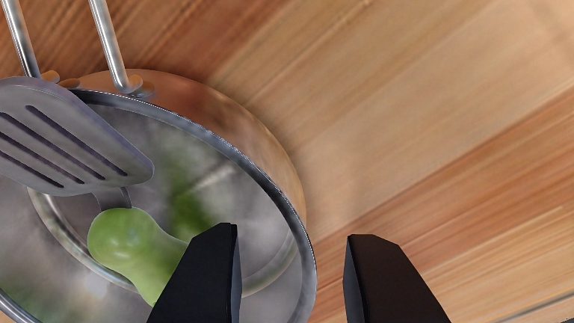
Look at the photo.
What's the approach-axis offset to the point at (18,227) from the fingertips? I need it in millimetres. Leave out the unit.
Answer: 13
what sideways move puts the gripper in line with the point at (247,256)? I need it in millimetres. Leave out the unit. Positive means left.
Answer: 15
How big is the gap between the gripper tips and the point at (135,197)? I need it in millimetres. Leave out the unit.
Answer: 54
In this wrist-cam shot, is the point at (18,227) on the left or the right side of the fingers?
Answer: left
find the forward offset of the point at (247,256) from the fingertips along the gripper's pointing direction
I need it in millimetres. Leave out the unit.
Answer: 17
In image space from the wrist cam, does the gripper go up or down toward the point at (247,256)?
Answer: down
